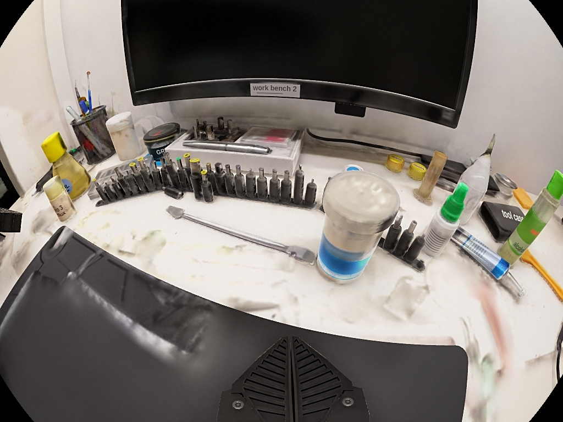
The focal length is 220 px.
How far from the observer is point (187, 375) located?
115 mm

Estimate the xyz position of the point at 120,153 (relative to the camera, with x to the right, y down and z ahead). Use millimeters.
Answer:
(-298, -106, 330)

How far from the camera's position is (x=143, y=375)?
0.356 feet

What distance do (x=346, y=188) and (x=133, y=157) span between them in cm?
38.8

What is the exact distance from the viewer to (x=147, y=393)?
0.099m

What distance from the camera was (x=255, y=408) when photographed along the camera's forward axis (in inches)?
2.49

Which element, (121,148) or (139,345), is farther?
(121,148)

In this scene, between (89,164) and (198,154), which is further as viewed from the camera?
(89,164)

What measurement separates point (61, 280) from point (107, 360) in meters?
0.123

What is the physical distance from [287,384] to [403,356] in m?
0.101

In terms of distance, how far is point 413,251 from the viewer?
177mm

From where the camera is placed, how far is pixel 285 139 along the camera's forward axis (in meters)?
0.304

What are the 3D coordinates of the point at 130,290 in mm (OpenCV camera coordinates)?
(-135, 71, 160)

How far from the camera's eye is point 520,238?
147mm

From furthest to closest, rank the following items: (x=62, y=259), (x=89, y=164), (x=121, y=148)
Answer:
(x=89, y=164), (x=121, y=148), (x=62, y=259)

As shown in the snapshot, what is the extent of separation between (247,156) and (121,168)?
21.4cm

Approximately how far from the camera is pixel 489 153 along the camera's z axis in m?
0.167

